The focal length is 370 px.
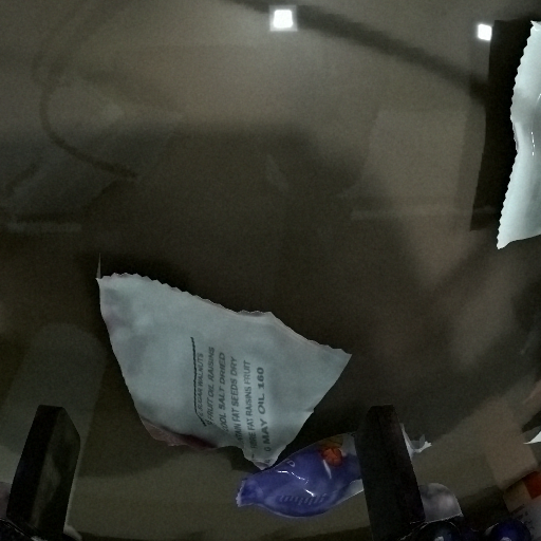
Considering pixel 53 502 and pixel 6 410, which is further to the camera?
pixel 6 410

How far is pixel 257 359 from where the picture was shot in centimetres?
9.5

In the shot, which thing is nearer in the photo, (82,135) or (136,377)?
(82,135)

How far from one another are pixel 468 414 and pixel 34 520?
0.723ft

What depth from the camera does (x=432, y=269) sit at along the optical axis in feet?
0.40

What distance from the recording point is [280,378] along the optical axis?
0.10 metres

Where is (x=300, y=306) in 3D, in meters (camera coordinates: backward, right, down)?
(-0.123, 0.010, 0.012)

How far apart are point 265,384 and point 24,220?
0.276 ft

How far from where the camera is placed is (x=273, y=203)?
0.329 feet

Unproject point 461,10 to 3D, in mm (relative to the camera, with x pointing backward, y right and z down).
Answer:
(-74, 55, -67)

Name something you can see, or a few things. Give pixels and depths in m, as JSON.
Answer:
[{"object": "white snack pack", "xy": [224, 393], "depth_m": 0.096}, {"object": "purple snack pack", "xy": [314, 473], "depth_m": 0.148}]

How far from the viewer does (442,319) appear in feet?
0.45

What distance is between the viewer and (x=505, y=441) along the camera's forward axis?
244mm

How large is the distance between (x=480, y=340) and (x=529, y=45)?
12.4cm

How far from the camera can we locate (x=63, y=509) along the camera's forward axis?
0.260 feet

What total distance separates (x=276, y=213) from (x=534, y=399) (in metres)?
0.24

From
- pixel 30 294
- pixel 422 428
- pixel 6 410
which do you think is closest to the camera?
pixel 30 294

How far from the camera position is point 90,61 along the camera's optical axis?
0.07 m
